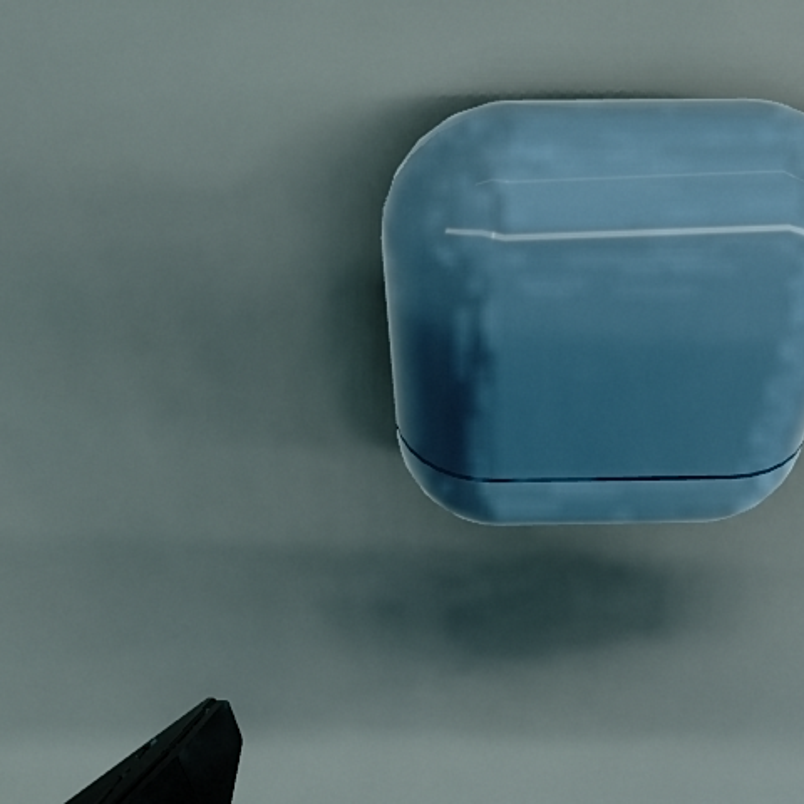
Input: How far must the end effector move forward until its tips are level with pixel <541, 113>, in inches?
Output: 0.4 in
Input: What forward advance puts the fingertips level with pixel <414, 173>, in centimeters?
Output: 0.7 cm
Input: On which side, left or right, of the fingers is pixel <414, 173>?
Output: left
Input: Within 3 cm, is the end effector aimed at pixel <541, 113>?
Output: no
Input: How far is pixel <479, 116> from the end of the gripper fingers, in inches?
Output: 2.9 in
